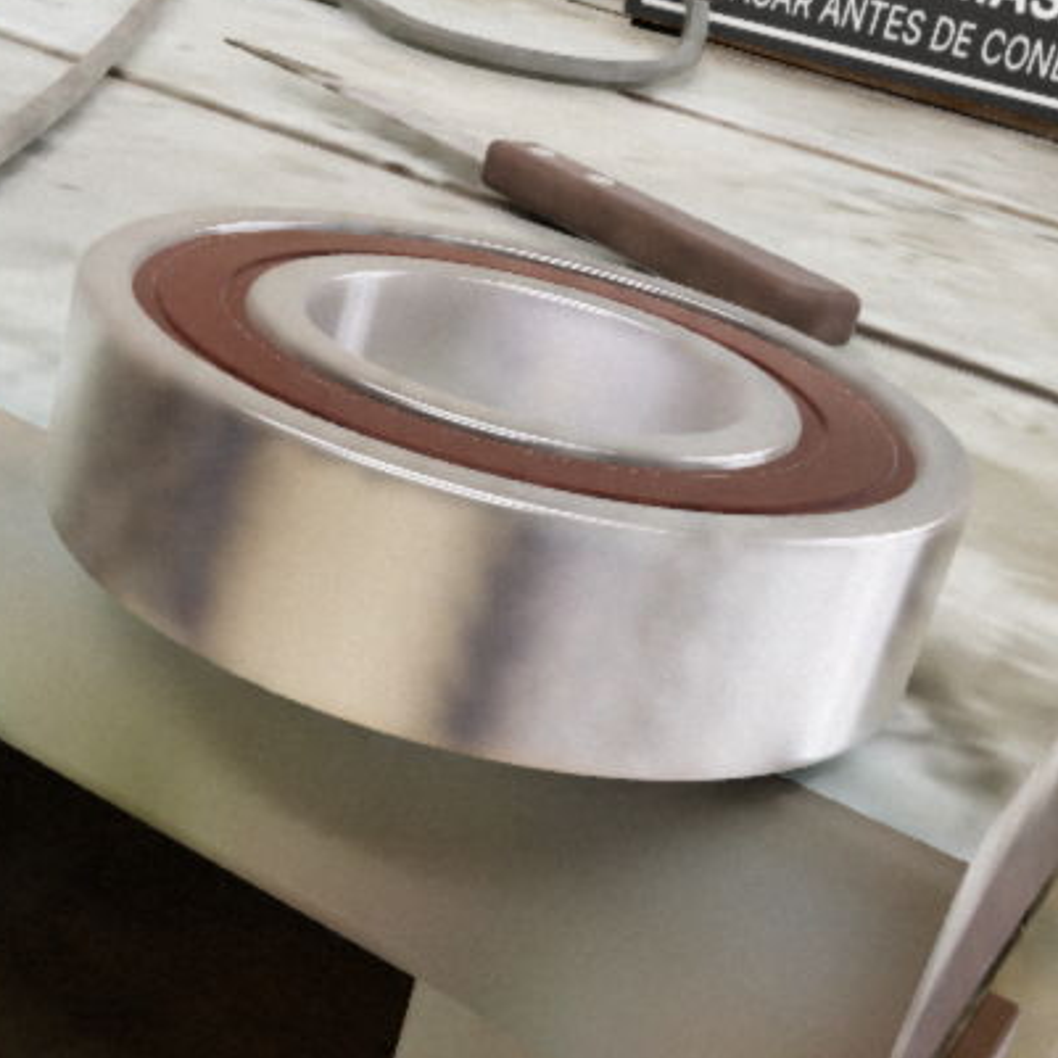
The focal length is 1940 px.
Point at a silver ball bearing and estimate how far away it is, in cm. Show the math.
Pixel: (362, 410)
Endpoints: (55, 387), (933, 607)
Size in pixels = √((933 - 55)² + (607 - 387)²) = 905 px
Real size ≈ 9.0 cm
Distance = focal length · real size / size in pixels = 1940 · 9.0 / 905 = 19.3 cm
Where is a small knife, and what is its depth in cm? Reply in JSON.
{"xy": [671, 249], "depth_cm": 36.9}
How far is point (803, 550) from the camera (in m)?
0.177
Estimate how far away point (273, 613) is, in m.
0.181
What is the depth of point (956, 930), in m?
0.201
